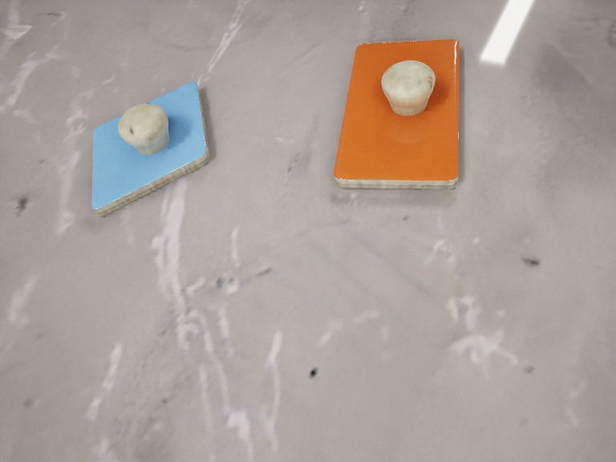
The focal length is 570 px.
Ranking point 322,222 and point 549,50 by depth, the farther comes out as point 549,50.
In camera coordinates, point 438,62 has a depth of 15.6 centimetres.
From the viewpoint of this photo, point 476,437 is 10.0 centimetres away.
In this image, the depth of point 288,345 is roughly 11.7 centimetres.
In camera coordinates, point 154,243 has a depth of 13.9 centimetres.
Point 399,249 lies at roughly 12.6 centimetres from the camera.
